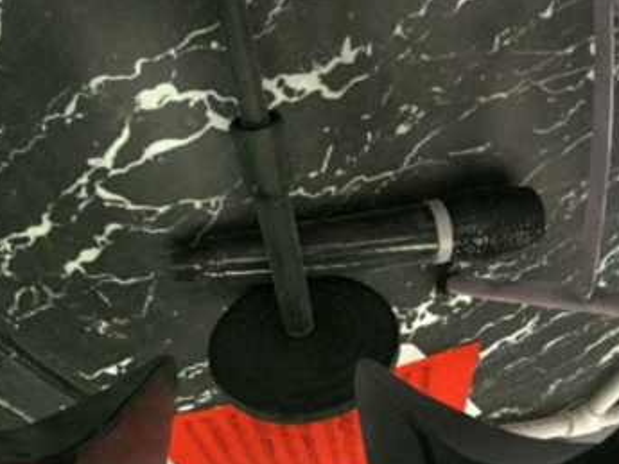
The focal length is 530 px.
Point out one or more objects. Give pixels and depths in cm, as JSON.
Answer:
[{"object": "black cylinder", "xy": [451, 224], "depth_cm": 29.4}]

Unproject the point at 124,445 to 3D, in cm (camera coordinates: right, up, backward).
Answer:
(-3.4, -4.1, -9.1)

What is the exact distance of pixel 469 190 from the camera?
1.005 ft

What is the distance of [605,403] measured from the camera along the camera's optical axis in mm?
574

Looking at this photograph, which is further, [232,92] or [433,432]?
[232,92]

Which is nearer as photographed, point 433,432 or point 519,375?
point 433,432

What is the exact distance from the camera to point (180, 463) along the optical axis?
0.480 m

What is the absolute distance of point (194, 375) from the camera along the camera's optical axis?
39.3 centimetres

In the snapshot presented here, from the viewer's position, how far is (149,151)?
0.860ft

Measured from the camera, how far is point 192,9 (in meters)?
0.220

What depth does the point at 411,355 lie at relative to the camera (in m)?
0.431

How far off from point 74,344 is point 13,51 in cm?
21.6

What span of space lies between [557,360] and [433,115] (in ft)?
1.180

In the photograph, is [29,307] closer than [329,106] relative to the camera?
No

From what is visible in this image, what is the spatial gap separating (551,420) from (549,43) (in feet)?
1.622

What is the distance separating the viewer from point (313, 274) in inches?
11.73

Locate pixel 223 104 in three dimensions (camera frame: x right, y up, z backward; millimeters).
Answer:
(-42, 62, -254)

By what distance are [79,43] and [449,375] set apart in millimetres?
404
